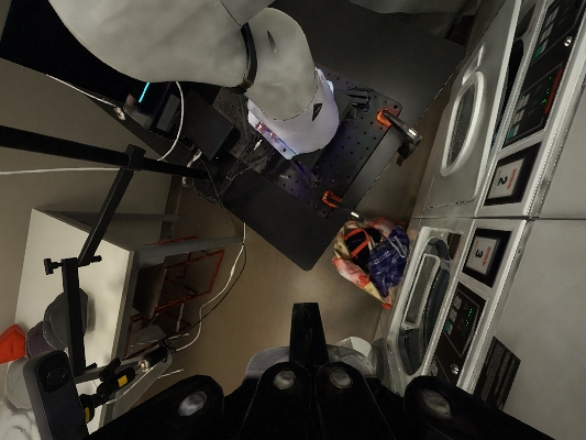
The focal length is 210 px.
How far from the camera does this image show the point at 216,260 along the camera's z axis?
1.94 m

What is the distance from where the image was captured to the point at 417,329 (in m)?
1.08

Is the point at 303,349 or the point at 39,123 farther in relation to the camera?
the point at 39,123

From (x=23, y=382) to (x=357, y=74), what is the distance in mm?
2039

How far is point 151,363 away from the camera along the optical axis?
345 millimetres

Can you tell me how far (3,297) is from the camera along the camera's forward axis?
3.941ft

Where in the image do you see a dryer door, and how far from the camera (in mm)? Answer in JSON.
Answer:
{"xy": [470, 129], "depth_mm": 663}

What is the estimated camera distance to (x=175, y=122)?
0.63 metres

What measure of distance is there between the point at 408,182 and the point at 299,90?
1366 mm

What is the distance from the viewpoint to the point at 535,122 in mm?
417

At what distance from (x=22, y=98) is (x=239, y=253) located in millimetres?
1456

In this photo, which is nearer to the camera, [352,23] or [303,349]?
[303,349]

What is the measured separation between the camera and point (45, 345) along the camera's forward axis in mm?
1048

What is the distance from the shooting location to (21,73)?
1057 mm

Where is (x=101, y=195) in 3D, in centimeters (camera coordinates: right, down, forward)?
(-129.4, -16.9, 148.8)

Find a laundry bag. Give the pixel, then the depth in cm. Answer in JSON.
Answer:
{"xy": [380, 221], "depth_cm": 136.7}

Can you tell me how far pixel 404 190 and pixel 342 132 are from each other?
112.6 centimetres

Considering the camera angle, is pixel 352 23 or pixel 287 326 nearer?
pixel 352 23

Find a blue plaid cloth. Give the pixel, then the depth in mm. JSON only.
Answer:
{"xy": [380, 263], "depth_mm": 1158}

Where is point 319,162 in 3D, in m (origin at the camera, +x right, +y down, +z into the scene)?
(0.066, -0.141, 0.521)
